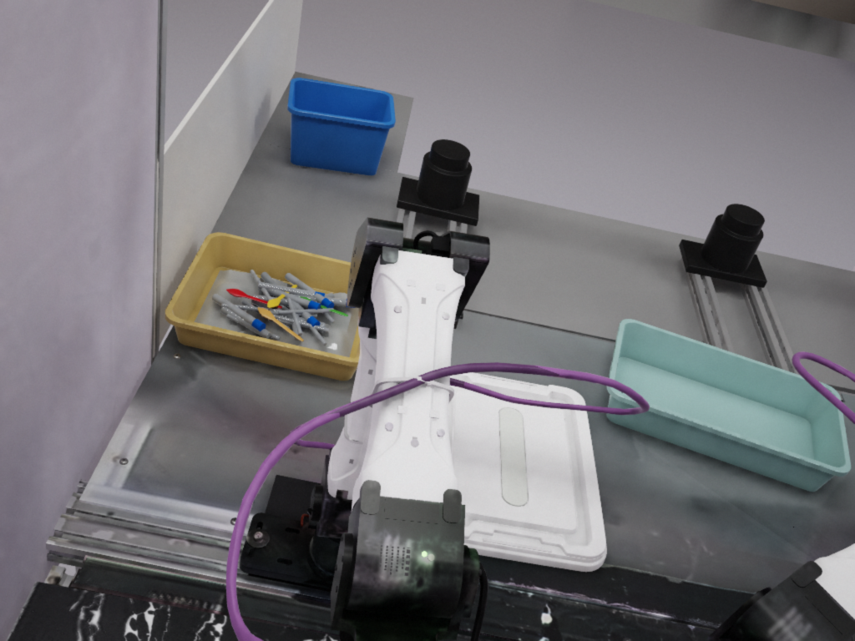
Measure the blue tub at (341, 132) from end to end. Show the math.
Real size ≈ 17.1 cm
Edge pixels: (290, 120), (387, 134)
Apparent size = √((387 - 290)² + (134 - 120)²) = 98 px
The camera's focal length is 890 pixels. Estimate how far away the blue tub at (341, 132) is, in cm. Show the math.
Depth = focal length × real size / apparent size = 890 × 17.1 / 98 = 155.3 cm
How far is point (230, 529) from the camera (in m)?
0.962
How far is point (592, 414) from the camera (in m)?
1.235
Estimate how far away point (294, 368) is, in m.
1.175
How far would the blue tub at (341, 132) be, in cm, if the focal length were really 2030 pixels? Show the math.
Depth = focal length × real size / apparent size = 2030 × 17.1 / 98 = 354.2 cm
